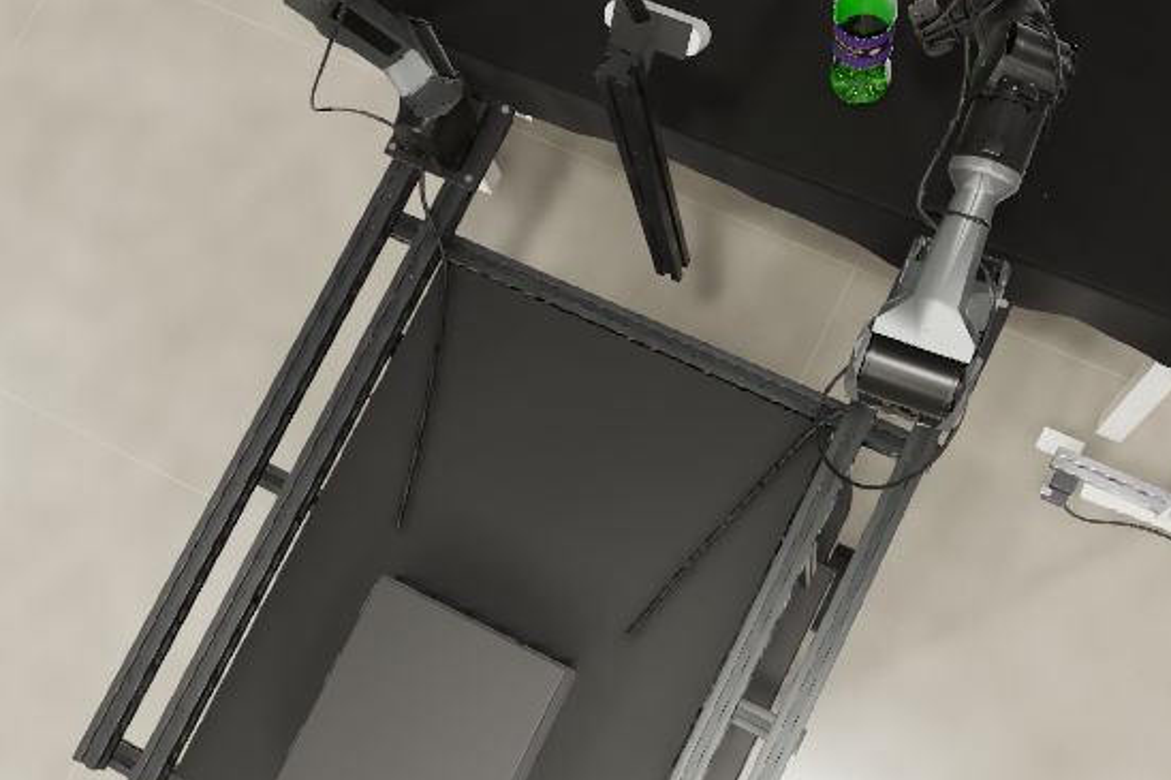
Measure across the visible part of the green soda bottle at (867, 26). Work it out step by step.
True size ≈ 6.0 cm
Opposite edges: (833, 25), (895, 27)
Size in pixels = √((895 − 833)² + (27 − 25)²) = 62 px
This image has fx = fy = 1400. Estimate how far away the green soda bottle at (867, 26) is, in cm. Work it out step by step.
Distance = focal length × true size / size in pixels = 1400 × 6.0 / 62 = 135.5 cm
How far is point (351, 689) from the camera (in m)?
1.484
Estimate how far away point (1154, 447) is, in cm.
213.5
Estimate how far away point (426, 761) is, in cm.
145.5
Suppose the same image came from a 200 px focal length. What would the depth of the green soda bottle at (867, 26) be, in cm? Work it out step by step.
Distance = focal length × true size / size in pixels = 200 × 6.0 / 62 = 19.4 cm
